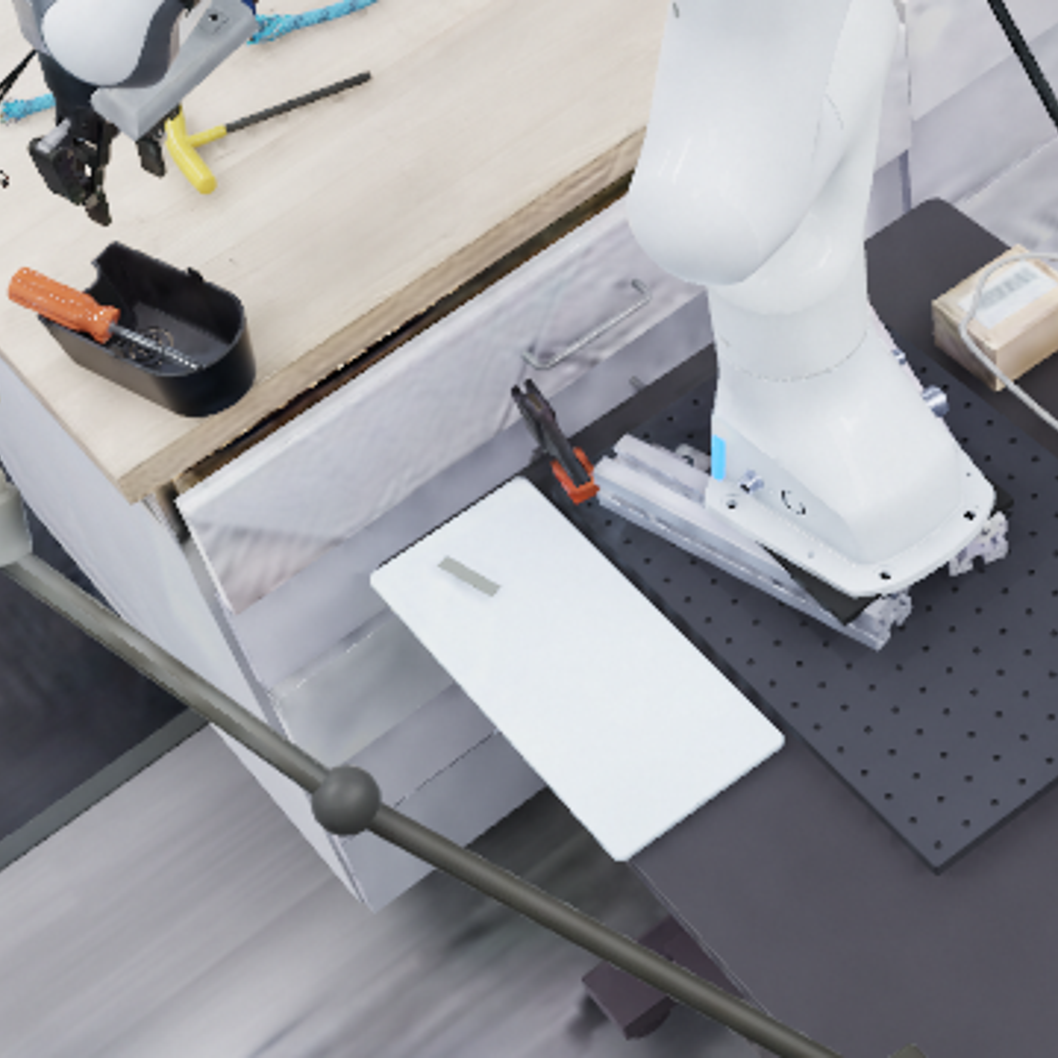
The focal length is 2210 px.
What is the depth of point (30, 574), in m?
1.289
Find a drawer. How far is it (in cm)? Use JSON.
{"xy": [383, 409], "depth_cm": 180.7}
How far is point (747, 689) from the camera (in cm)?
162.8
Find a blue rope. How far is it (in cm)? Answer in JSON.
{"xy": [283, 27], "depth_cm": 200.0}
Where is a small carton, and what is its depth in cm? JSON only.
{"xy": [1018, 324], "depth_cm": 172.7}
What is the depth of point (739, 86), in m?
1.316
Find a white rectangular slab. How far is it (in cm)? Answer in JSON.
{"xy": [536, 606], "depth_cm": 170.7}
